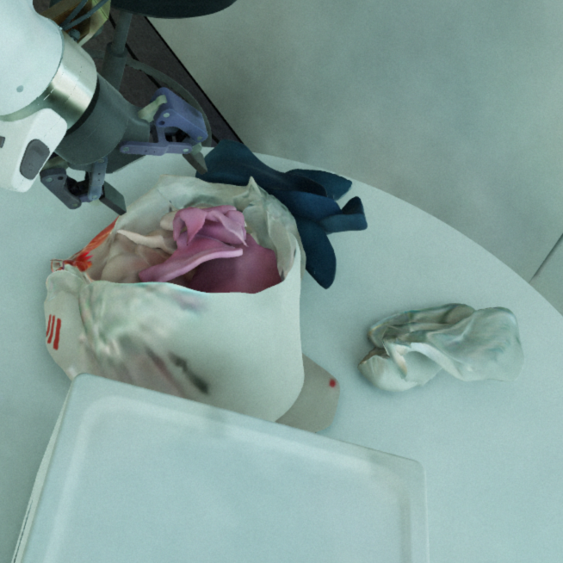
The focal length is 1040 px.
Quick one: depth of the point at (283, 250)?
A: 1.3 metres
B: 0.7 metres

A

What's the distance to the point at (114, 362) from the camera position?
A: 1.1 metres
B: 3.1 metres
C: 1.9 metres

A

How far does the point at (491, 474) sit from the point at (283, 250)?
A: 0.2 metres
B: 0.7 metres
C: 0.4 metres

C

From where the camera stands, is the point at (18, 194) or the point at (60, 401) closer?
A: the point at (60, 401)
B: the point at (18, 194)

A

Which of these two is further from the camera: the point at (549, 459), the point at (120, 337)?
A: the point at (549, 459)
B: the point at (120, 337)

A

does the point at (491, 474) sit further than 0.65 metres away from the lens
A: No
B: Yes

B

